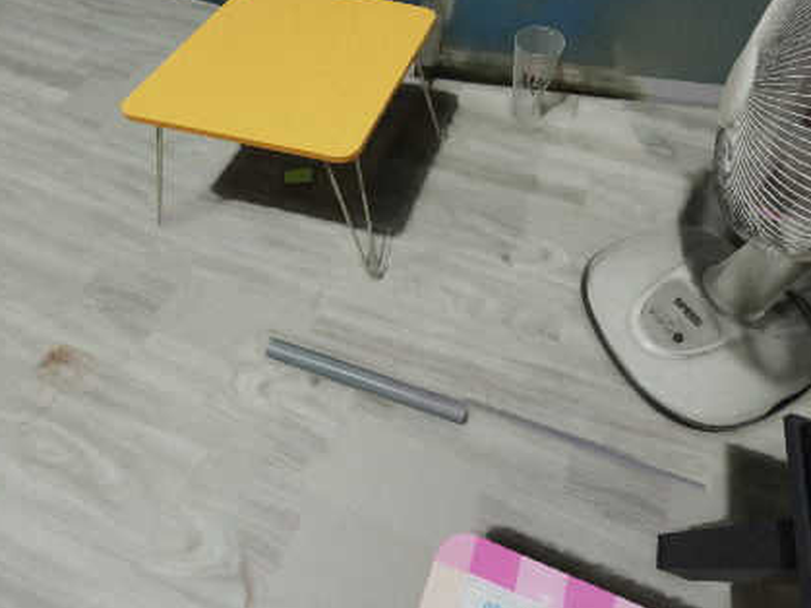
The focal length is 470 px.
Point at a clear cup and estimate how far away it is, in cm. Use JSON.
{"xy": [537, 70], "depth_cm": 97.4}
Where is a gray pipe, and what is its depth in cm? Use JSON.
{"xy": [434, 407], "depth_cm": 69.7}
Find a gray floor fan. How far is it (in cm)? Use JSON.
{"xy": [726, 364], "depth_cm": 73.7}
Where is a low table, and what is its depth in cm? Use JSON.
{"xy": [277, 51], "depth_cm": 75.5}
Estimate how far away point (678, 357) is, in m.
0.742
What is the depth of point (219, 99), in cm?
68.6
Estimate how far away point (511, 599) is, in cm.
36.0
